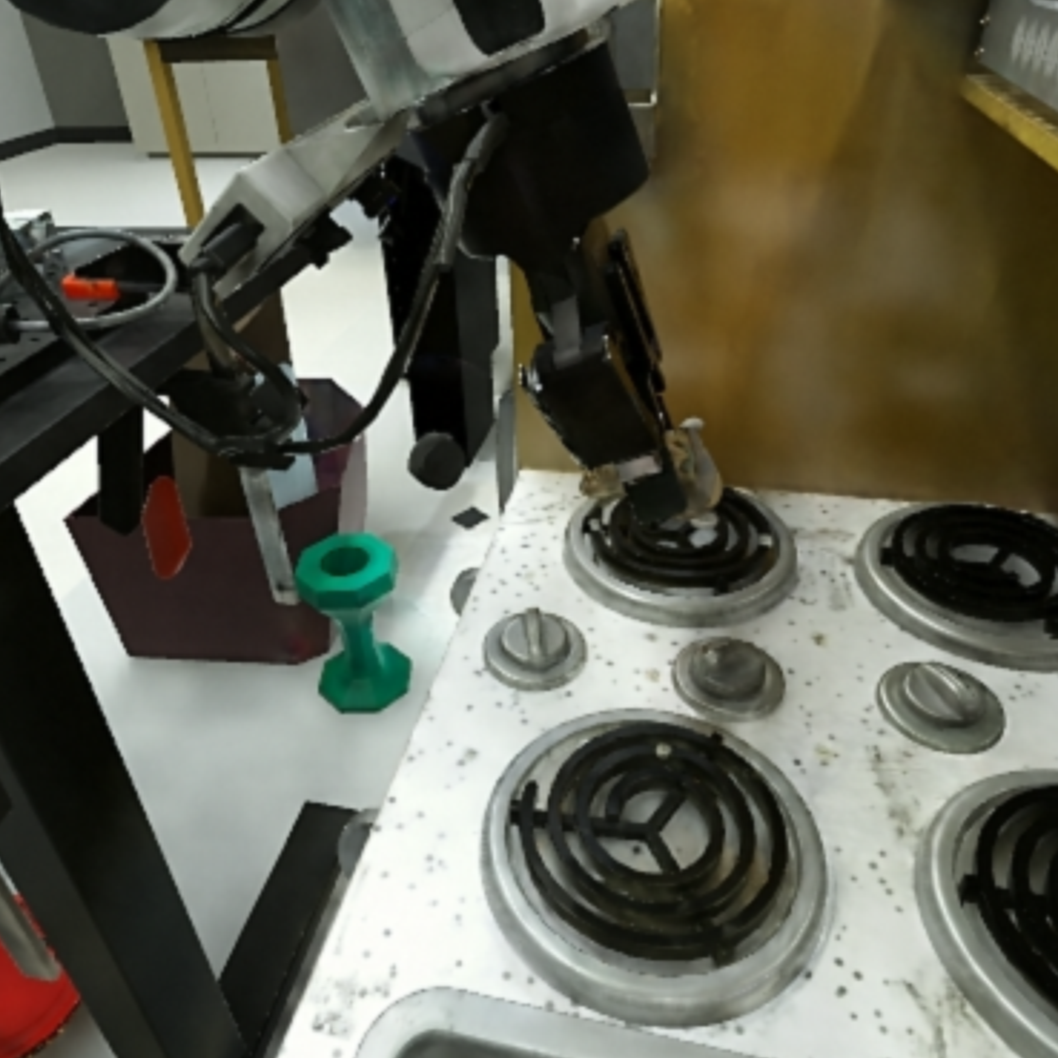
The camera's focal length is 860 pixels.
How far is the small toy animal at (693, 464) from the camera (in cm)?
37.0
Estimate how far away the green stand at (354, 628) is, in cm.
117.2
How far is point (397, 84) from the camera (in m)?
0.266
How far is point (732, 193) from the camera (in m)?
0.468
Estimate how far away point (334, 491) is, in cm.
116.7
